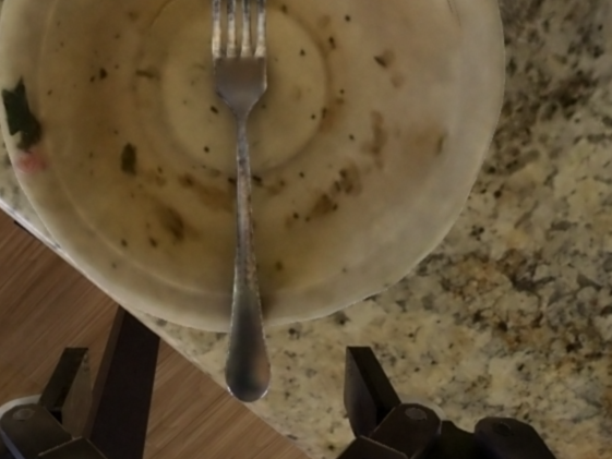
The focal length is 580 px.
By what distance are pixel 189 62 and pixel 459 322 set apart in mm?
220

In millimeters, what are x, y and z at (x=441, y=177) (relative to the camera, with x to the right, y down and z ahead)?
(57, -23, 267)

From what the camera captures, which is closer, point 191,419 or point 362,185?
point 362,185

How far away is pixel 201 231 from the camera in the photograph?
0.973 feet

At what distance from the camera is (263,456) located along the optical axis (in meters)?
1.508

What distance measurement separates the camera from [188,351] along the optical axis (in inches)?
13.74

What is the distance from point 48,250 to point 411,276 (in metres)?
1.082

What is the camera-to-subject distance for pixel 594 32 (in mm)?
322

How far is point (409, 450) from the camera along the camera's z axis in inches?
5.36

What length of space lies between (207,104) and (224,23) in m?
0.039

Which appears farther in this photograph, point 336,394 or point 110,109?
point 336,394

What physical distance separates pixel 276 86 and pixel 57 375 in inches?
7.16

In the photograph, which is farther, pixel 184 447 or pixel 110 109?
pixel 184 447

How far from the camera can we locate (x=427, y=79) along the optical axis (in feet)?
0.888

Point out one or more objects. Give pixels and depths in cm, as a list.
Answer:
- silver fork (250, 343): 26.5 cm

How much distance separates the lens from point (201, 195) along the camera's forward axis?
0.303 m

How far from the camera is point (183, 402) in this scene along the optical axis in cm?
141.9

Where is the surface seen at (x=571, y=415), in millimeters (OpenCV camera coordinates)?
(166, 119, 406)
